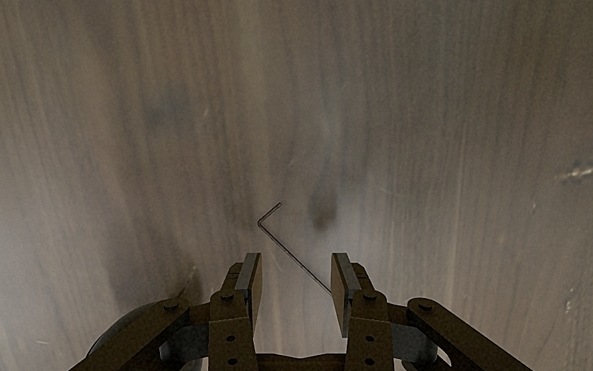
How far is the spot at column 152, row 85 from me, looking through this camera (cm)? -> 17.8 centimeters
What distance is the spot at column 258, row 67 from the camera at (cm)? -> 17.7 centimeters
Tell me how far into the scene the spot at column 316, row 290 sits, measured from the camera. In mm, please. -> 206 millimeters
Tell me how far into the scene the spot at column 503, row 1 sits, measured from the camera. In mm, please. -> 172 millimeters
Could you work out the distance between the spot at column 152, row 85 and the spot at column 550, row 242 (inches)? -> 9.5 inches
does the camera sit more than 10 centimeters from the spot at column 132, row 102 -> Yes
